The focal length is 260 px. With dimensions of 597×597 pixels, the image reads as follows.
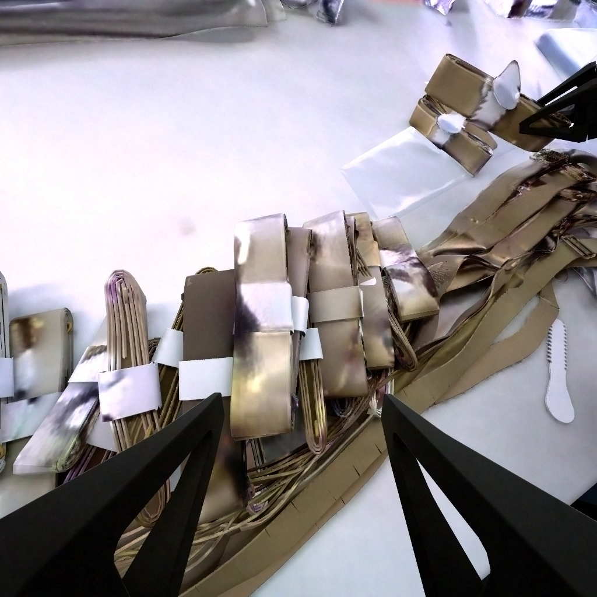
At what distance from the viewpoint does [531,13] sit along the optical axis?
97.5cm

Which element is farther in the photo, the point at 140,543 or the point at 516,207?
the point at 516,207

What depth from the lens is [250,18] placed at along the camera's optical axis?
57.1 cm

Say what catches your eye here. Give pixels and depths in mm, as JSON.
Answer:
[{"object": "wrapped strap", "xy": [260, 378], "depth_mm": 194}, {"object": "flat serrated strip", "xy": [562, 401], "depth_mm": 399}, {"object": "beige strap", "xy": [325, 485], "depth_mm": 271}, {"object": "flat clear plastic bag", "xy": [417, 164], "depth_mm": 527}]

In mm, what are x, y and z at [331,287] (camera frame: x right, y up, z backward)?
(33, 11, -259)

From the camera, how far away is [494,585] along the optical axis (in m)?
0.049

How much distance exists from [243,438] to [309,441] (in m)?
0.081

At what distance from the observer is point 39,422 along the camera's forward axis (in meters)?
0.238

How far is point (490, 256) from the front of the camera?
1.434ft

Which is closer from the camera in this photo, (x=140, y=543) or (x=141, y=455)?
(x=141, y=455)

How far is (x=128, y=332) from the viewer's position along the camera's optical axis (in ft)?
0.676

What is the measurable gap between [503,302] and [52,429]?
0.596 metres

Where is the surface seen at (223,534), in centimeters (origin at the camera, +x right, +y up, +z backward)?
(-6.6, -20.9, -22.9)

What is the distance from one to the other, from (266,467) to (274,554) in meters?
0.084

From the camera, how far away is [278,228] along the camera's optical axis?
0.232m

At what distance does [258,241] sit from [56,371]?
0.244 metres

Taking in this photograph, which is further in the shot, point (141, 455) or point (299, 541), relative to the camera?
point (299, 541)

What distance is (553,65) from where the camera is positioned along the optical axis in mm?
862
